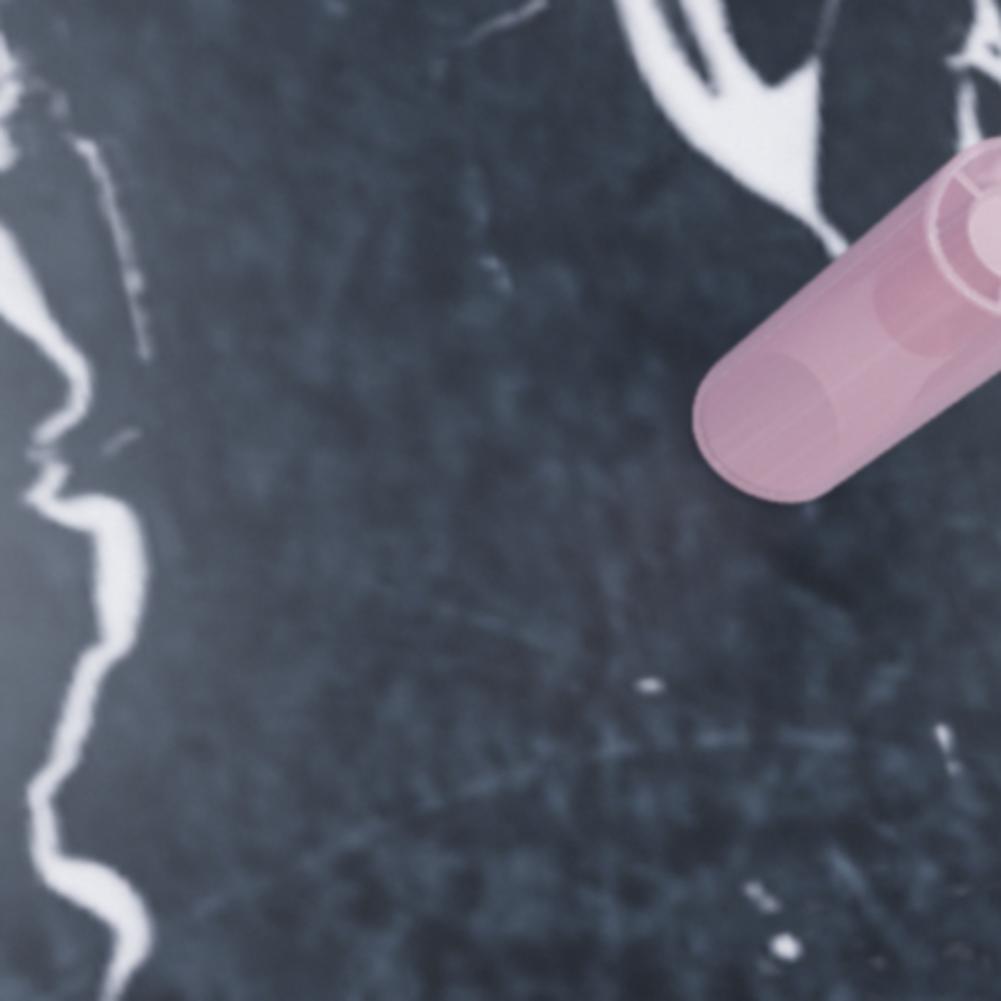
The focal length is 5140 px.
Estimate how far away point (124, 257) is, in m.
0.336
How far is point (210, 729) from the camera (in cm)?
32.7
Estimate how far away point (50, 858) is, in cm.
31.9
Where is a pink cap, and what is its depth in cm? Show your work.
Pixel: (898, 318)
Opposite edges: (843, 254), (954, 402)
Span in the image = √((954 - 843)² + (402 - 254)²) = 185 px
True span ≈ 1.2 cm
Depth = focal length · true span / span in the image = 5140 · 1.2 / 185 = 33.3 cm
